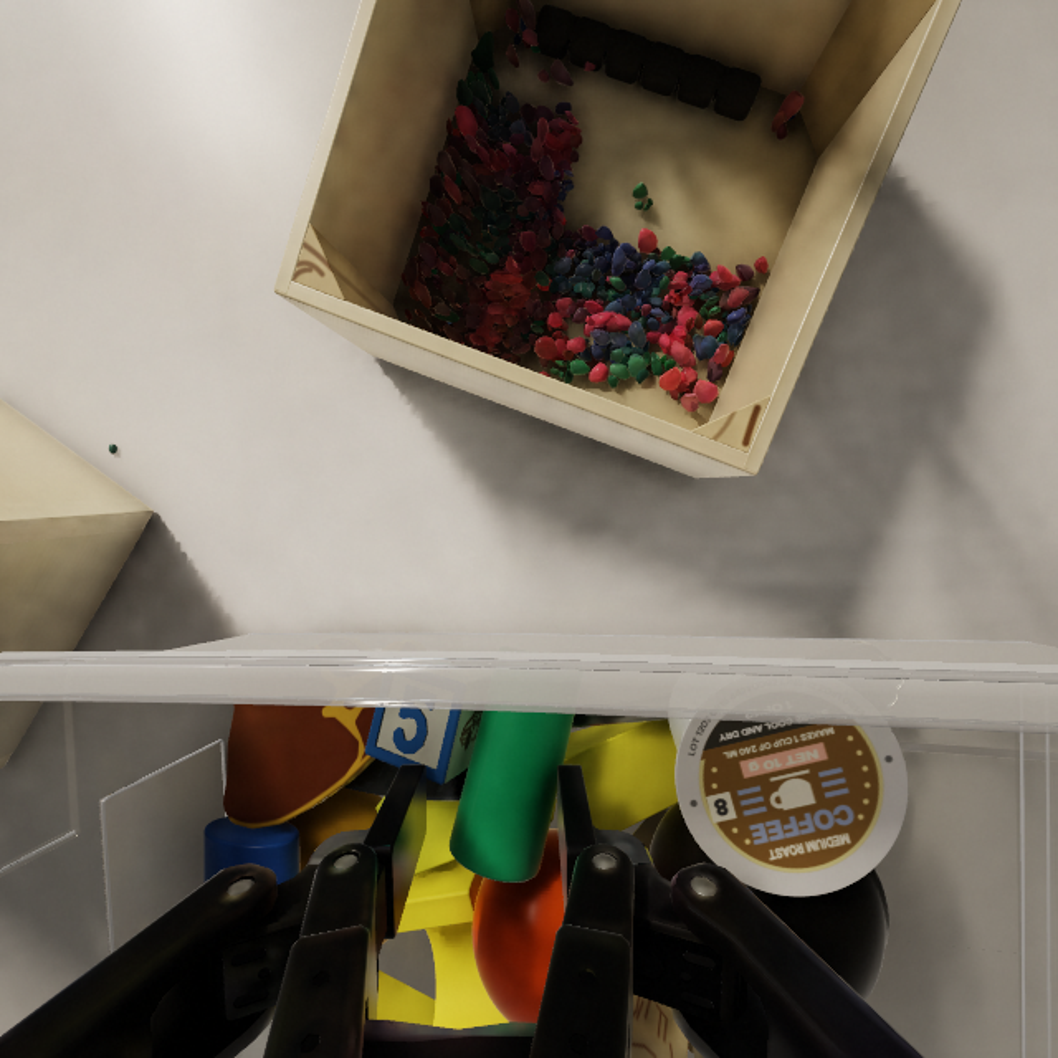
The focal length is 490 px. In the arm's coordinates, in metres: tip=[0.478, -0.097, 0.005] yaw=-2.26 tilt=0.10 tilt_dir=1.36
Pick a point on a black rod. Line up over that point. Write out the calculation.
Black rod: pixel (653, 70)
Where the gripper would land: (501, 760)
Error right in the picture ≈ 0.048 m
Error up in the picture ≈ 0.228 m
Picture right, in the arm's axes = (cos(yaw), sin(yaw)) = (cos(-2.26), sin(-2.26)) = (-0.636, -0.772)
Picture up, in the arm's axes = (-sin(yaw), cos(yaw)) = (0.772, -0.636)
Move = error right × picture right + error up × picture up = 0.048 × (-0.636, -0.772) + 0.228 × (0.772, -0.636) = (0.145, -0.182) m
New position = tip + move = (0.478, -0.097) + (0.145, -0.182) = (0.623, -0.279) m
Distance to move = √(0.145² + (-0.182)²) = 0.233 m
Lined up before the move (within 0.02 m)? 0.233 ≥ 0.02, so no
